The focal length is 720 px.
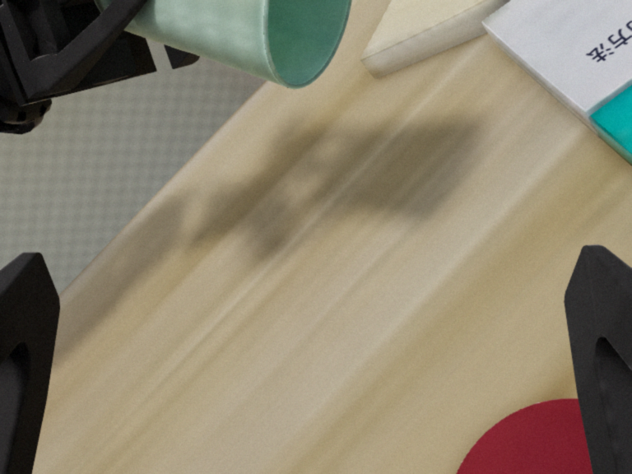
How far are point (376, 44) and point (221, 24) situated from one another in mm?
255

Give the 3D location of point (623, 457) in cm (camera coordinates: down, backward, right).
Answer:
(3.3, -10.6, 4.5)

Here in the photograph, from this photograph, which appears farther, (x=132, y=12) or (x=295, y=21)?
(x=295, y=21)

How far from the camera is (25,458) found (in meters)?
0.115

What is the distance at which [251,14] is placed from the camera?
0.299 metres

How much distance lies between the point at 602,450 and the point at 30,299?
0.304 feet

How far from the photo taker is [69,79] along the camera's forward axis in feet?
1.156

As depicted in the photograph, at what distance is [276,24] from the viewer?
37.3 cm

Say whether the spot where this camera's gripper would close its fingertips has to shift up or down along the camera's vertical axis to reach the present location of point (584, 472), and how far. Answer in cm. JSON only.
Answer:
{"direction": "down", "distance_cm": 8.0}

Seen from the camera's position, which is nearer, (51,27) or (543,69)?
(51,27)

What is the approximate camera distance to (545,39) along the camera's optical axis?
415 millimetres

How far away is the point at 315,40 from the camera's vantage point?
1.195 feet

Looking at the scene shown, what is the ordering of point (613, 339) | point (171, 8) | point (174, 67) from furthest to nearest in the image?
point (174, 67) → point (171, 8) → point (613, 339)

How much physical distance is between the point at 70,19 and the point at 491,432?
1.019 feet

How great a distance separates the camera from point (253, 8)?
0.297m

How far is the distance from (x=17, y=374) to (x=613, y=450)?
9.2 centimetres

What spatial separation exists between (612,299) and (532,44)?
0.346 m

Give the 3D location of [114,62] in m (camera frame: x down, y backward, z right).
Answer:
(-0.096, -0.397, -0.111)

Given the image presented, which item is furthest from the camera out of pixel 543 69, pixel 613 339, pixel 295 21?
pixel 543 69

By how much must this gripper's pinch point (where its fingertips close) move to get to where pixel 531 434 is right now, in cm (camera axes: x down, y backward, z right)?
(7.2, -16.2, 8.7)

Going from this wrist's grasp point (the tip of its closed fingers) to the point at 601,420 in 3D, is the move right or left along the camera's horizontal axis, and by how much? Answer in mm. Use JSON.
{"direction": "right", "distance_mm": 45}

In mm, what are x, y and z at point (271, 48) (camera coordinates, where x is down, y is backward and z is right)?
(-96, -367, -23)

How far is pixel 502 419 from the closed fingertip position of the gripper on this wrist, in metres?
0.204

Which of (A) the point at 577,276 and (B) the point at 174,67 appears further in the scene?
(B) the point at 174,67

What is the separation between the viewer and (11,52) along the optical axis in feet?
1.154

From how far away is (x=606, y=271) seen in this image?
10.7 centimetres

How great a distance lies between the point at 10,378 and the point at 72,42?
26.3 centimetres
